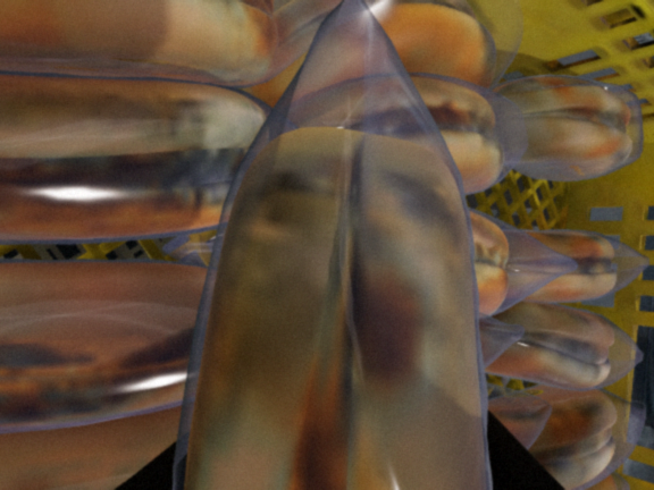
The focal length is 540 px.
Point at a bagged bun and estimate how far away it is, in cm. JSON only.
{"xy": [321, 347], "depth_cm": 5.7}
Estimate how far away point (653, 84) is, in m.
0.34
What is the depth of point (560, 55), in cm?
32.4
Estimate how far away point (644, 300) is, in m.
1.19
